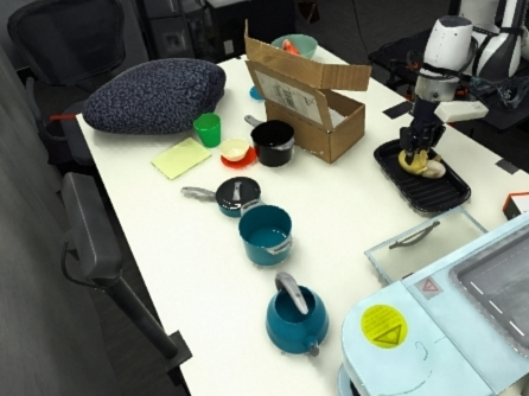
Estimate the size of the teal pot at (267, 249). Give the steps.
Physical size: about 13.5 cm
Opposite edges: (263, 202), (267, 266)
Size in the image = sqrt((267 - 263)^2 + (266 - 202)^2) = 64 px
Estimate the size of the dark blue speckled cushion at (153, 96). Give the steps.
Physical size: about 38.9 cm
Opposite edges: (90, 96), (222, 96)
Size in the image = 222 - 90 = 132 px
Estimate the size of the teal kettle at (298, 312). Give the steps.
Physical size: about 12.2 cm
Opposite edges: (289, 353), (305, 286)
Size in the image = sqrt((305 - 289)^2 + (353 - 286)^2) = 69 px
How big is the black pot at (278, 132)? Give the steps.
Physical size: about 13.5 cm
Opposite edges: (269, 120), (269, 167)
Size in the image = 167 - 120 = 47 px
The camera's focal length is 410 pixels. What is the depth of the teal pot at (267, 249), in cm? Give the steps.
Distance from the camera = focal length * physical size / size in the image = 410 * 13.5 / 64 = 86.5 cm
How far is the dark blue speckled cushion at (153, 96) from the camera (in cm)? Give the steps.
Distance from the camera = focal length * physical size / size in the image = 410 * 38.9 / 132 = 120.8 cm
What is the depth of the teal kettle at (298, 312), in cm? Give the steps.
Distance from the camera = focal length * physical size / size in the image = 410 * 12.2 / 69 = 72.5 cm
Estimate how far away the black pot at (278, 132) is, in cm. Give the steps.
Distance from the camera = focal length * physical size / size in the image = 410 * 13.5 / 47 = 117.8 cm
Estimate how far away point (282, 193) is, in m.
1.052
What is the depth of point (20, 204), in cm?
127.1
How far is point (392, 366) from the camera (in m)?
0.528
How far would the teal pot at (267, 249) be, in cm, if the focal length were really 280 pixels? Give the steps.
Distance from the camera = focal length * physical size / size in the image = 280 * 13.5 / 64 = 59.1 cm
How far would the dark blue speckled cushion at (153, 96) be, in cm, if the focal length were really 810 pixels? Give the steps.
Distance from the camera = focal length * physical size / size in the image = 810 * 38.9 / 132 = 238.7 cm
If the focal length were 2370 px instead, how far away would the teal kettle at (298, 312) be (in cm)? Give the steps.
Distance from the camera = focal length * physical size / size in the image = 2370 * 12.2 / 69 = 419.0 cm
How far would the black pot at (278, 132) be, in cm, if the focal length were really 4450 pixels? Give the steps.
Distance from the camera = focal length * physical size / size in the image = 4450 * 13.5 / 47 = 1278.2 cm
